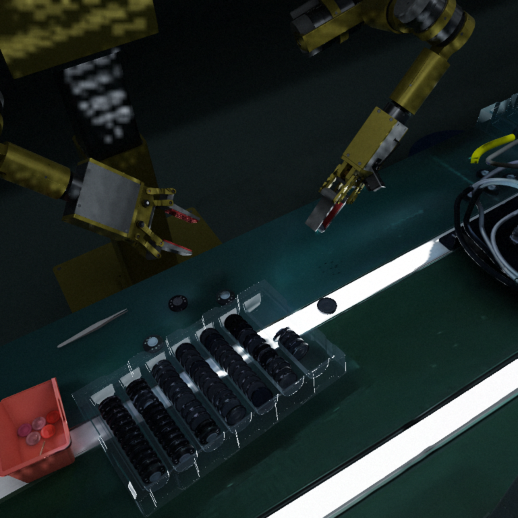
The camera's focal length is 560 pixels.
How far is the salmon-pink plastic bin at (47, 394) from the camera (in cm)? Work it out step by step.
Physical span ≈ 14.1 cm
Edges: (19, 391), (40, 477)
Span in pixels = √((40 − 19)² + (477 − 391)²) = 89 px
Distance from the camera = focal length × physical span / span in pixels = 560 × 14.1 / 89 = 88.7 cm
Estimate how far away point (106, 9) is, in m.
1.05
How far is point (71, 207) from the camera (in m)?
0.79
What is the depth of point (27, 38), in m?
1.01
